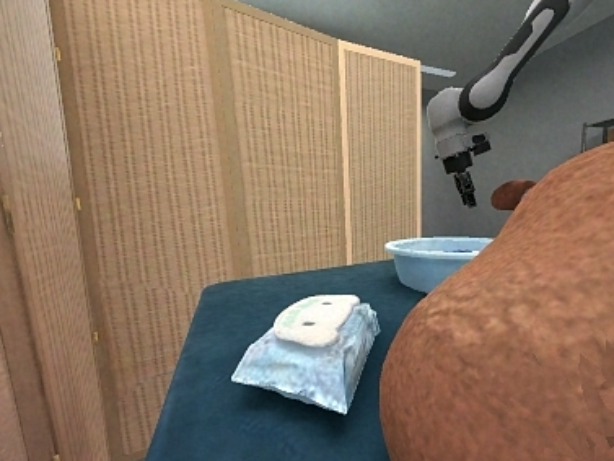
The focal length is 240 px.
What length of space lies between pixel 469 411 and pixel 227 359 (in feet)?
0.890

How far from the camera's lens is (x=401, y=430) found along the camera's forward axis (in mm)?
95

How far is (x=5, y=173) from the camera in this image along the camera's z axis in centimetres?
42.9

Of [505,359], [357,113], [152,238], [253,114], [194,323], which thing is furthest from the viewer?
[357,113]

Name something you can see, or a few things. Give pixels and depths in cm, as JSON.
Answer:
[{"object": "light blue wet wipes pack", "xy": [311, 341], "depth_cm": 20.6}]

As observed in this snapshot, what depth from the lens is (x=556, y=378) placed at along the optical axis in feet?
0.219

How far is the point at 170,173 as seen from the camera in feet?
2.957

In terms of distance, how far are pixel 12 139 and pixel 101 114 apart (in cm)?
46.0

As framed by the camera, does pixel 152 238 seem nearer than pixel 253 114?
Yes

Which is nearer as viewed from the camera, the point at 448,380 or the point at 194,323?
the point at 448,380

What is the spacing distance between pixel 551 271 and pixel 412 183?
54.69 inches

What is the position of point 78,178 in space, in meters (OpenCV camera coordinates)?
(-0.723, -0.159, 0.844)

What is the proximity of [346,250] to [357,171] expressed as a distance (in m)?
0.394

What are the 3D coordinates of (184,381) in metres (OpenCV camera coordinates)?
(-0.124, 0.158, 0.249)

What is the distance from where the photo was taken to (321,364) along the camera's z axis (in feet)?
0.639

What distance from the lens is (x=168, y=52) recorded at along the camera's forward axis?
2.946 feet

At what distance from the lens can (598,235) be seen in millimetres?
81

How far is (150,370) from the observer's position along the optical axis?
2.941 feet
